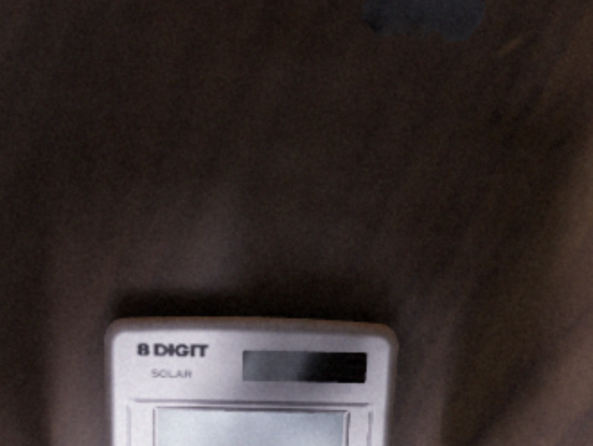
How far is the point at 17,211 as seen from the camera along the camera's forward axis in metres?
0.185

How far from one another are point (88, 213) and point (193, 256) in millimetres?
22

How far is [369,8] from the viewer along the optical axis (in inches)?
7.06

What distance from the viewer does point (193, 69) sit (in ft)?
0.592

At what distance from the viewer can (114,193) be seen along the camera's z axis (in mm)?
186

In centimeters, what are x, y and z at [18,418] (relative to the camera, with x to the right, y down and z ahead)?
(-5.7, 4.0, 19.6)

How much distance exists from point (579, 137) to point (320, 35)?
0.053 meters

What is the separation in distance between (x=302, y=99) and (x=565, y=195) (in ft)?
0.177

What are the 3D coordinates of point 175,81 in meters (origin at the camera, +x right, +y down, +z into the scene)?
(-0.023, -0.026, 0.181)

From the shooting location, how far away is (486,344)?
19.8 centimetres

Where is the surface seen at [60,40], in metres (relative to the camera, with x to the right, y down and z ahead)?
(-0.044, -0.034, 0.178)

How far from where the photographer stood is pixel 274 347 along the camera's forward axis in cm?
18.7

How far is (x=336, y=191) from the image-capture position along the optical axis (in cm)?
18.8

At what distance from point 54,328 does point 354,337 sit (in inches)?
2.35

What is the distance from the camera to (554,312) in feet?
0.645

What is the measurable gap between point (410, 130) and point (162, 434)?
7.7 cm

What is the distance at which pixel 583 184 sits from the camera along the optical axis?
19.0 centimetres
